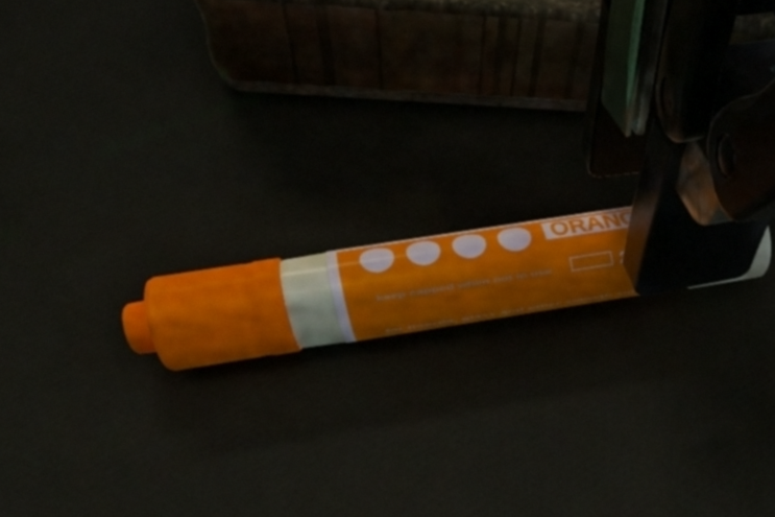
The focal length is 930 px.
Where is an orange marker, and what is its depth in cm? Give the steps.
Location: (485, 271)
Opposite edges: (454, 232), (467, 322)
Apparent size = sqrt((467 - 454)**2 + (322 - 232)**2) = 91 px
Actual size ~ 1.7 cm
Distance from the camera = focal length * actual size / apparent size = 930 * 1.7 / 91 = 17.4 cm
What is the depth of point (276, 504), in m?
0.17
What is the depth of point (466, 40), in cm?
19.8
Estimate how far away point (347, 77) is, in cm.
20.8
